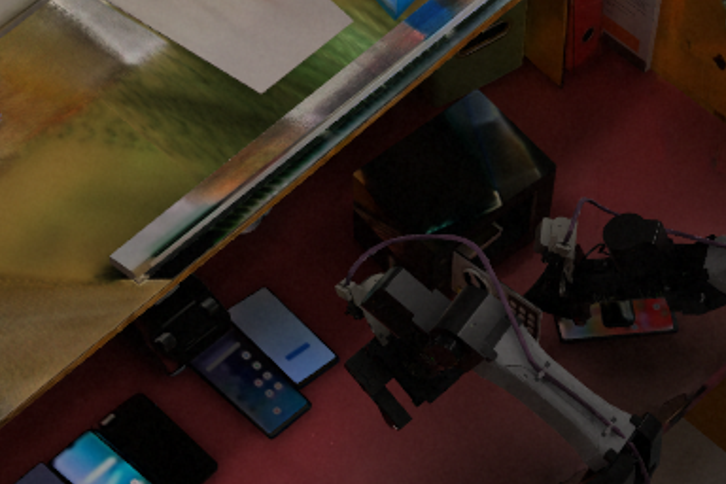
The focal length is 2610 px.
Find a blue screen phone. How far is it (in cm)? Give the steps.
Pixel: (267, 411)
Opposite edges: (231, 406), (271, 363)
Size in pixels = √((271 - 231)² + (406 - 363)²) = 59 px
Physical size ≈ 8.2 cm
Distance = focal length × physical size / size in pixels = 2610 × 8.2 / 59 = 362.7 cm
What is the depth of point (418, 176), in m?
3.458
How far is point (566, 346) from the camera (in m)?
3.487
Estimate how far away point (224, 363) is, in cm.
348.7
